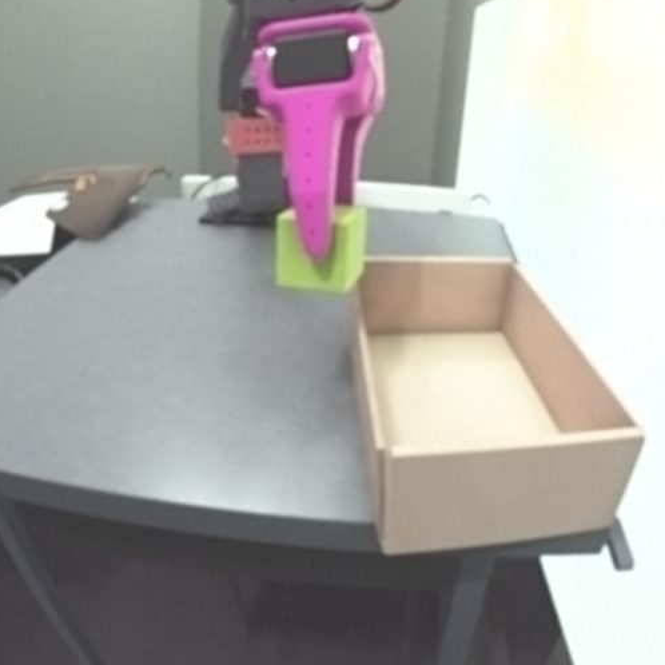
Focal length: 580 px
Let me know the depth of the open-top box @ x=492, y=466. Approximately 184 millimetres.
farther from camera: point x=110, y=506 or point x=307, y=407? Point x=307, y=407.
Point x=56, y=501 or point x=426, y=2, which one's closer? Point x=56, y=501.
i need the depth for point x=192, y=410 Approximately 285 millimetres.
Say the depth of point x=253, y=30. Approximately 228 millimetres.
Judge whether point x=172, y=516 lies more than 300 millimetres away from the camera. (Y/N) N.
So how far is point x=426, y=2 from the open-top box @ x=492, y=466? Approximately 1960 millimetres.
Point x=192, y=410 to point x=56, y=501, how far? Approximately 83 millimetres.
